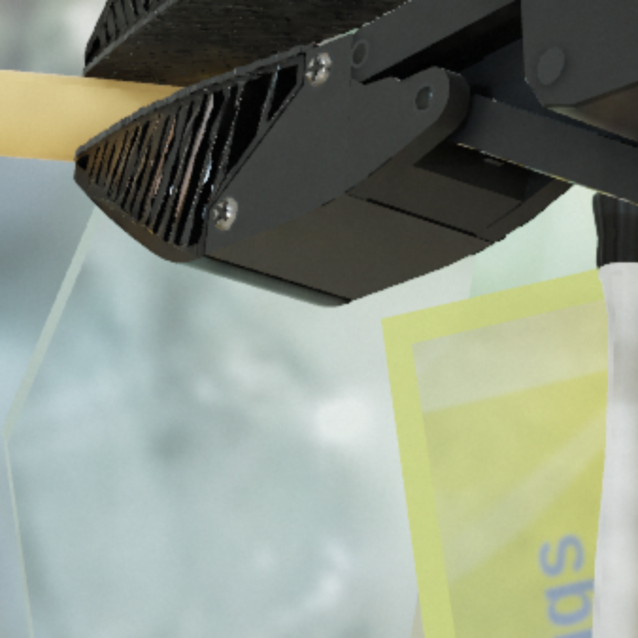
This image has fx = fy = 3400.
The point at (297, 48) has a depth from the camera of 46 cm.
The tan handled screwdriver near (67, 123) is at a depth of 51 cm.
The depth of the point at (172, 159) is 48 cm.
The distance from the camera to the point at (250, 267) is 47 cm.
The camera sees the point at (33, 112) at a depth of 51 cm.
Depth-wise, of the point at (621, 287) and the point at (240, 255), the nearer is the point at (240, 255).
